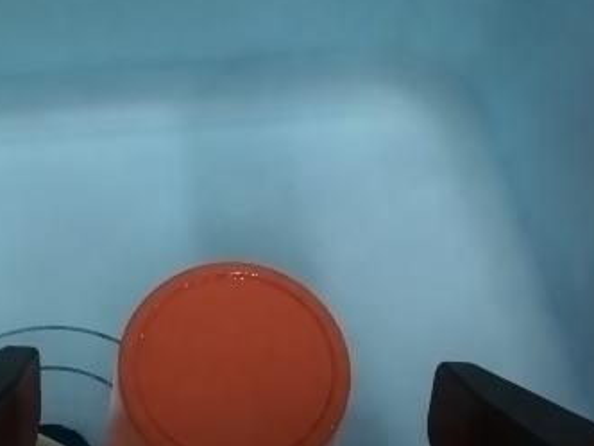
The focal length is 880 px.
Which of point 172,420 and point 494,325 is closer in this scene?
point 172,420

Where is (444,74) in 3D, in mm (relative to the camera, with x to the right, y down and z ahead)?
(32, -32, 200)

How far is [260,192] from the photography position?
0.190 m

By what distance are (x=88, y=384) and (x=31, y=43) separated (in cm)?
7.1

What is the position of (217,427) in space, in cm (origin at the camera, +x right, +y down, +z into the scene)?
(-1.0, 2.6, 10.9)

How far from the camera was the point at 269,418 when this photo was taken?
111 mm

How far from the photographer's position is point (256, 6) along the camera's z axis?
0.182 meters

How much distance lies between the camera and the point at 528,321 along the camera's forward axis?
0.584 ft

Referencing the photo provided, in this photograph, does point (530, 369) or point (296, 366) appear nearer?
point (296, 366)

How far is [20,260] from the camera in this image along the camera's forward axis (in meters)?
0.175

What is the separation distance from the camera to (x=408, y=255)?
18.6 centimetres

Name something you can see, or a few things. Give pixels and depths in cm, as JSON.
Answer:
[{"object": "red tumbler", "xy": [206, 366], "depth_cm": 11.3}]

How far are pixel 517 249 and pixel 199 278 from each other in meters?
0.086

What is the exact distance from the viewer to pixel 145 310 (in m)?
0.115

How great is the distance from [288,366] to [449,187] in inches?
3.60

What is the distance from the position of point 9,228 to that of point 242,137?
5.5 centimetres

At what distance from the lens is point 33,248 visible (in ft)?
0.580

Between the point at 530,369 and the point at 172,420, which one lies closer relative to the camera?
the point at 172,420
